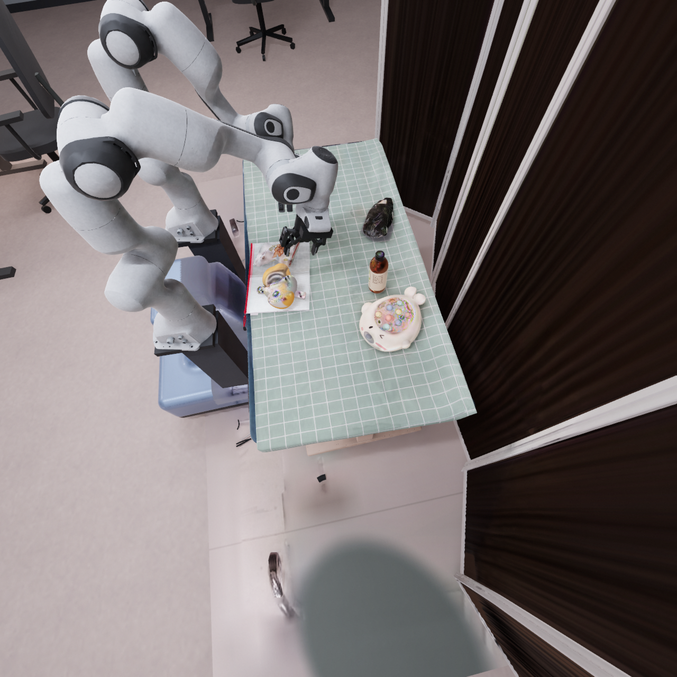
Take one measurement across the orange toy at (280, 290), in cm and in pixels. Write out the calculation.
True size: about 15.0 cm
Opposite edges: (266, 270), (290, 305)
Size in pixels = sqrt((290 - 266)^2 + (305 - 270)^2) = 42 px
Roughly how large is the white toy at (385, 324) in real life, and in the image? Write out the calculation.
True size: about 21.5 cm
Opposite edges: (361, 334), (420, 312)
Size in pixels = sqrt((420 - 361)^2 + (334 - 312)^2) = 63 px
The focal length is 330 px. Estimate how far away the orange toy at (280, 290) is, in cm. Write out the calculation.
Distance from the camera = focal length * true size / size in pixels = 330 * 15.0 / 42 = 117.9 cm
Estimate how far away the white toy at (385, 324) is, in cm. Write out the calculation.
Distance from the camera = focal length * true size / size in pixels = 330 * 21.5 / 63 = 112.6 cm
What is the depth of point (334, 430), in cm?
101.9
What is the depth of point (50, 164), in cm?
63.0
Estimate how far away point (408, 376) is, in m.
1.084
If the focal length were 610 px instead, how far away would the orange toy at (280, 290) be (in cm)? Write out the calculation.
Distance from the camera = focal length * true size / size in pixels = 610 * 15.0 / 42 = 217.9 cm
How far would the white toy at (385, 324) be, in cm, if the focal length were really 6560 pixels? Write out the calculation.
Distance from the camera = focal length * true size / size in pixels = 6560 * 21.5 / 63 = 2238.7 cm
